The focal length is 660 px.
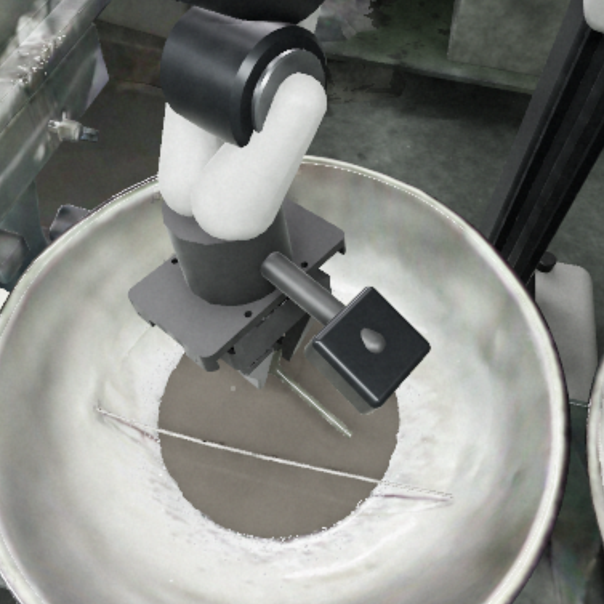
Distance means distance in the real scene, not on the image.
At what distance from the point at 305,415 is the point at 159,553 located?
0.117 m

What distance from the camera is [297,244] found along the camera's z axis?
350 millimetres

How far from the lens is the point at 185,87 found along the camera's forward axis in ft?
0.877

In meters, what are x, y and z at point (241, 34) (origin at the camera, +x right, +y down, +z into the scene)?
(-0.024, -0.106, 0.252)

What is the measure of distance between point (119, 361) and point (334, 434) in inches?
5.73

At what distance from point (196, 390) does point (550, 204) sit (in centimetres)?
75.4

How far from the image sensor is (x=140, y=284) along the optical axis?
1.136ft

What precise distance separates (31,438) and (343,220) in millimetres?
235

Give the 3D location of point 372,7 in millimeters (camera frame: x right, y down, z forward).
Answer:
(204, -856, 1816)

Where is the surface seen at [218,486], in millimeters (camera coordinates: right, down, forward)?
(-49, 109, 416)

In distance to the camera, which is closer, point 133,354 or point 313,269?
point 313,269

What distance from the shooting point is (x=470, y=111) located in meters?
1.891

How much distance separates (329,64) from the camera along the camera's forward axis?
1829 millimetres

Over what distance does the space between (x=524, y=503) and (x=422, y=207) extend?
0.191 m

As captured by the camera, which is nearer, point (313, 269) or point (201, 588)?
point (313, 269)

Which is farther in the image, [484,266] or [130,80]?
[130,80]

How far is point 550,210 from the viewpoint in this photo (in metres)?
1.017

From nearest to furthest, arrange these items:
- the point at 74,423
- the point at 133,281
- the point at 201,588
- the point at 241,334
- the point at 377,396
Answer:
the point at 377,396 < the point at 241,334 < the point at 201,588 < the point at 74,423 < the point at 133,281

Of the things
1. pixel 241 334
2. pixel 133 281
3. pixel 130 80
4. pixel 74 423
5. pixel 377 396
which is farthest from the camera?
pixel 130 80

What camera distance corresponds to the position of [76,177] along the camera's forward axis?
5.616 feet

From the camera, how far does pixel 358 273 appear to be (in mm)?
474

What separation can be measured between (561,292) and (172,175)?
1.200m

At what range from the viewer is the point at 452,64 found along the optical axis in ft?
5.693
